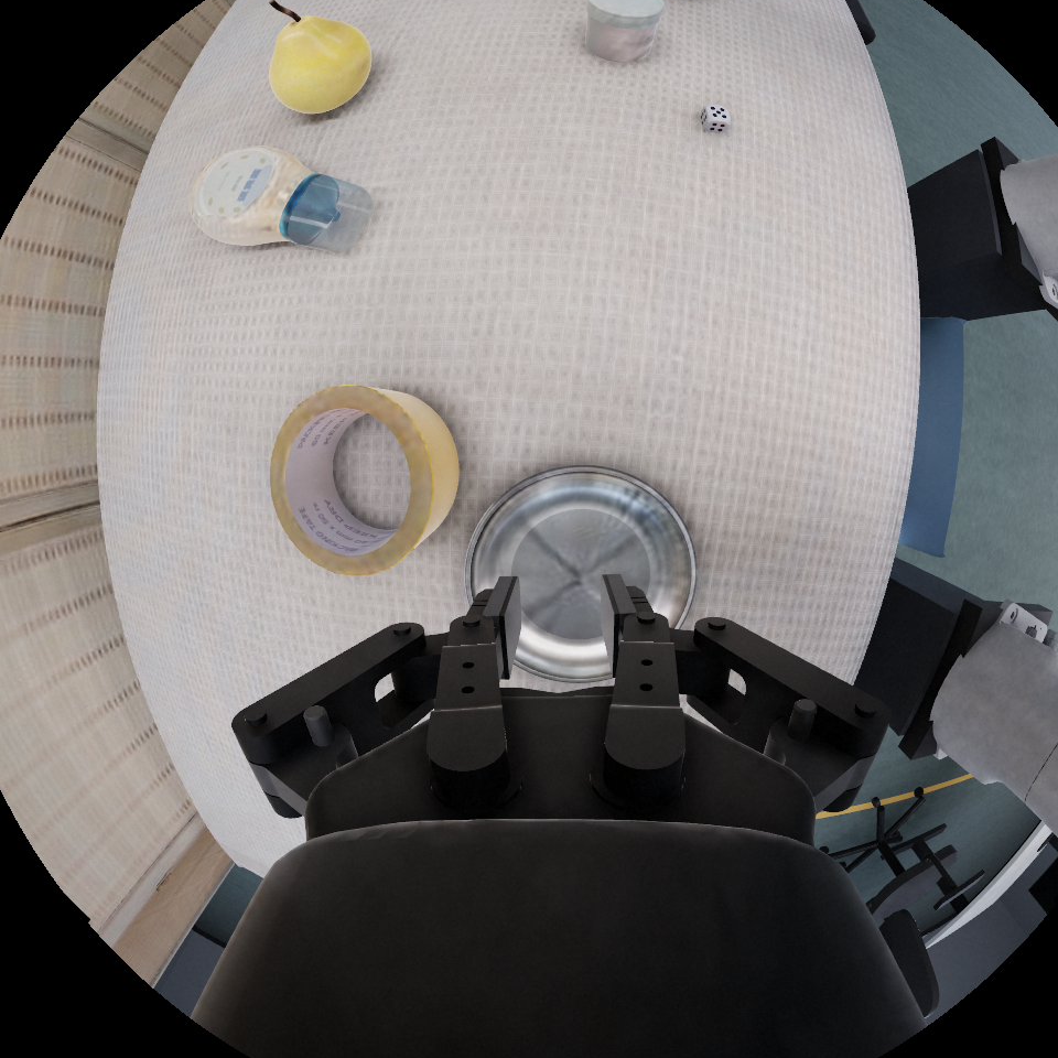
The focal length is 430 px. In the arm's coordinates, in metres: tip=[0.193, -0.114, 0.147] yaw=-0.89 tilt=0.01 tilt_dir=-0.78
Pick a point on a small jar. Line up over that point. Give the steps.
Small jar: pixel (618, 45)
Where the gripper would land: (559, 533)
Error right in the image ≈ 0.045 m
Error up in the image ≈ 0.340 m
Image right, in the arm's axes = (cos(yaw), sin(yaw)) = (cos(-0.89), sin(-0.89)) = (0.629, -0.777)
Image up, in the arm's axes = (-sin(yaw), cos(yaw)) = (0.777, 0.629)
Move = error right × image right + error up × image up = 0.045 × (0.629, -0.777) + 0.340 × (0.777, 0.629) = (0.292, 0.179) m
Target = tip + move = (0.193, -0.114) + (0.292, 0.179) = (0.485, 0.065) m
Length of the move = √(0.292² + 0.179²) = 0.342 m
Lined up already (within 0.02 m)? 0.342 ≥ 0.02, so no
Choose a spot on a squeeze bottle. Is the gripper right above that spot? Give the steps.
Squeeze bottle: pixel (233, 205)
Where the gripper would land: (559, 533)
Error right in the image ≈ -0.207 m
Error up in the image ≈ 0.227 m
Image right, in the arm's axes = (cos(yaw), sin(yaw)) = (cos(-0.89), sin(-0.89)) = (0.629, -0.777)
Image up, in the arm's axes = (-sin(yaw), cos(yaw)) = (0.777, 0.629)
Move = error right × image right + error up × image up = -0.207 × (0.629, -0.777) + 0.227 × (0.777, 0.629) = (0.046, 0.304) m
Target = tip + move = (0.193, -0.114) + (0.046, 0.304) = (0.239, 0.190) m
Length of the move = √(0.046² + 0.304²) = 0.307 m
Lined up (within 0.02 m)? 0.307 ≥ 0.02, so no
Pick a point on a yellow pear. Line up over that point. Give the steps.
Yellow pear: pixel (342, 83)
Where the gripper would land: (559, 533)
Error right in the image ≈ -0.141 m
Error up in the image ≈ 0.316 m
Image right, in the arm's axes = (cos(yaw), sin(yaw)) = (cos(-0.89), sin(-0.89)) = (0.629, -0.777)
Image up, in the arm's axes = (-sin(yaw), cos(yaw)) = (0.777, 0.629)
Move = error right × image right + error up × image up = -0.141 × (0.629, -0.777) + 0.316 × (0.777, 0.629) = (0.157, 0.308) m
Target = tip + move = (0.193, -0.114) + (0.157, 0.308) = (0.350, 0.194) m
Length of the move = √(0.157² + 0.308²) = 0.346 m
Lined up already (within 0.02 m)? 0.346 ≥ 0.02, so no
